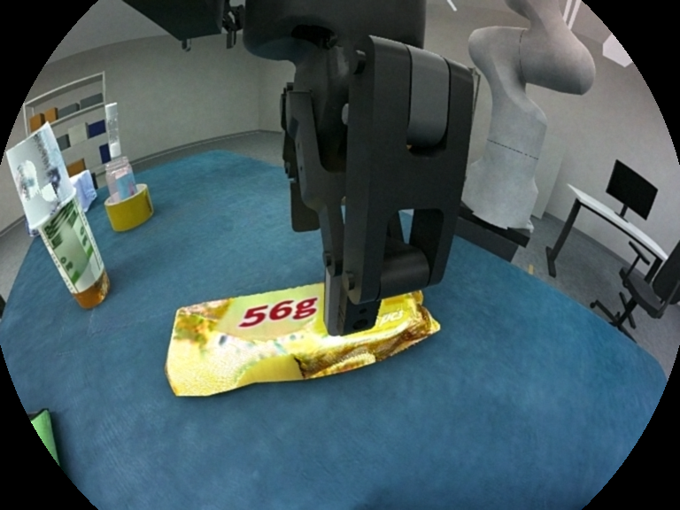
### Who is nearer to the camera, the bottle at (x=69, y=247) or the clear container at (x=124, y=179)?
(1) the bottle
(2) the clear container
1

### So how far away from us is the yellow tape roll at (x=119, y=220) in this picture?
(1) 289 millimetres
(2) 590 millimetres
1

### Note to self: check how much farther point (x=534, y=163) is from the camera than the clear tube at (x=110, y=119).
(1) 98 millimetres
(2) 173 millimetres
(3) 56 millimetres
1

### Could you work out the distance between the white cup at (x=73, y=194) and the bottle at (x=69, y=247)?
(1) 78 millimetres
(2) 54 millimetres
2

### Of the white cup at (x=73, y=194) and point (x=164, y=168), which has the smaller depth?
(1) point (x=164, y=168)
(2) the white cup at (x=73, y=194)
2

